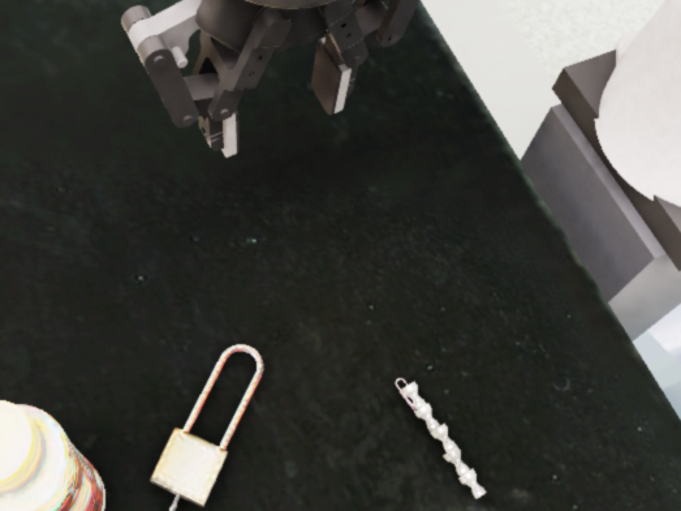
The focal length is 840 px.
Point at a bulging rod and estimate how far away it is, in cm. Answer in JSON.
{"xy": [464, 473], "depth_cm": 52.0}
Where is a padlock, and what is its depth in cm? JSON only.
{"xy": [185, 452], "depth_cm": 52.3}
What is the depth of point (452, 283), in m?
0.586
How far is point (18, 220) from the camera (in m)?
0.614
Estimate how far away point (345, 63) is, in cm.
38.9
